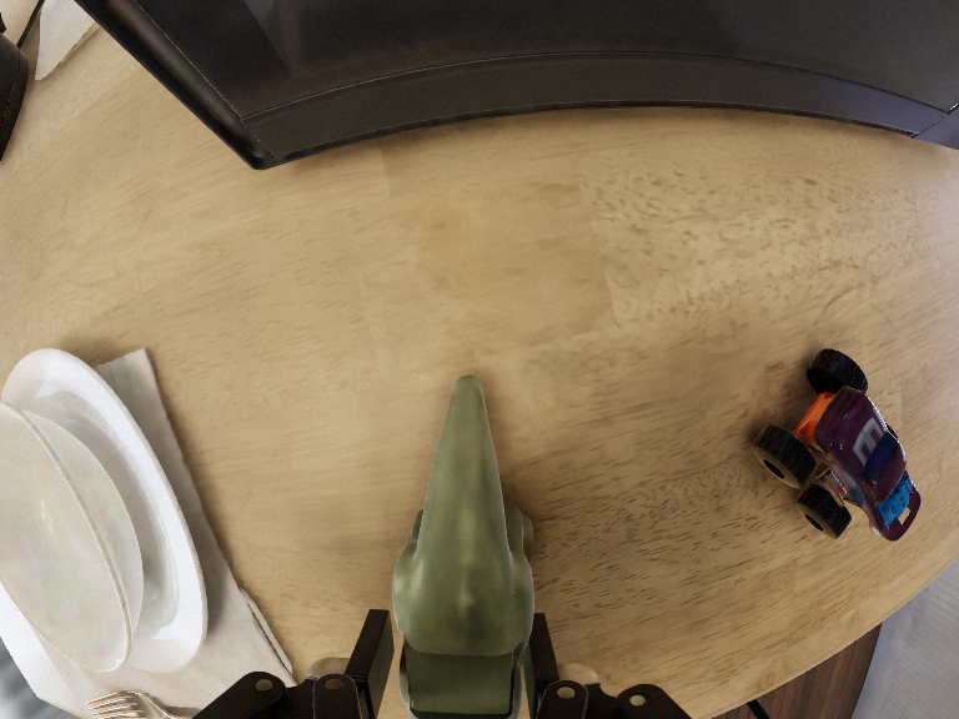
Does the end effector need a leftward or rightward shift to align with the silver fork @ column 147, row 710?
Left.

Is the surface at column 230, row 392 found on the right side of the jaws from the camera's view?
No.

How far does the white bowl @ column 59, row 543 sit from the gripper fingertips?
Roughly 228 millimetres.

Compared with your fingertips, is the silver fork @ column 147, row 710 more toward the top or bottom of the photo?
Bottom.

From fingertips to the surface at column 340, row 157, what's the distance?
Roughly 179 millimetres.

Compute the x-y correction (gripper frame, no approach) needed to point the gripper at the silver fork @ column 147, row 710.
213 millimetres left / 138 millimetres down.

